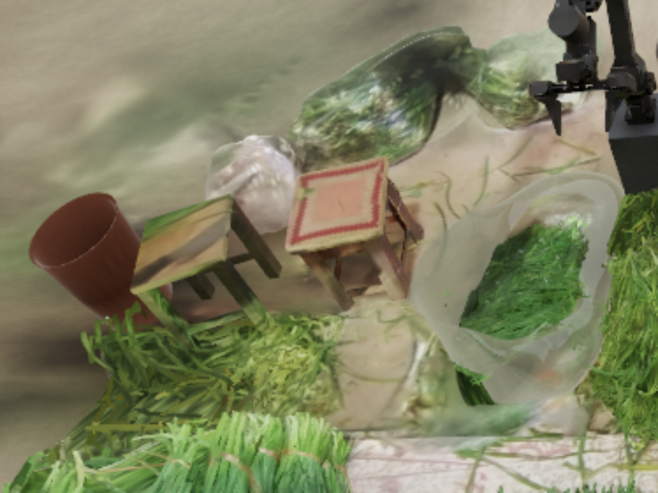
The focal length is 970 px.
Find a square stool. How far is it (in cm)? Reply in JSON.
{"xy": [380, 256], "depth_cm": 229.6}
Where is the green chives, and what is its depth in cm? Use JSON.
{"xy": [542, 335], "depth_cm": 201.6}
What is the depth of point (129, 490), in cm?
192.7
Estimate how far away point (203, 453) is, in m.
1.937
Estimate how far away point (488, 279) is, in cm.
231.9
